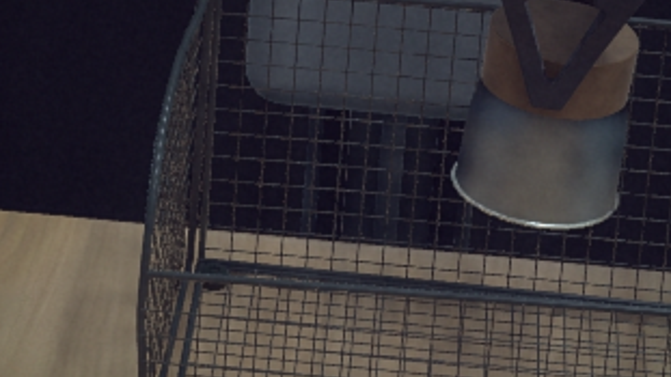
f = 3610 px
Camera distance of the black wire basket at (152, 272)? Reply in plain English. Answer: The camera is 1.60 meters from the black wire basket at (152, 272).
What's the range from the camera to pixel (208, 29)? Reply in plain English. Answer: Roughly 1.76 meters from the viewpoint.
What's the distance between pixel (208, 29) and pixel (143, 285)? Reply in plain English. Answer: roughly 0.20 meters
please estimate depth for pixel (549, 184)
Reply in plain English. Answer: 1.64 meters from the camera.
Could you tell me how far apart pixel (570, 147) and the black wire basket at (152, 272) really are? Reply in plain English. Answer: My estimate is 0.20 meters.
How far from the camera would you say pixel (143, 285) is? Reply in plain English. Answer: The depth is 1.60 meters.
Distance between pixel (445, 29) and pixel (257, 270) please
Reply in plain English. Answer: The distance is about 0.23 meters.
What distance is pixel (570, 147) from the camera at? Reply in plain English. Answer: 1.64 meters or so.
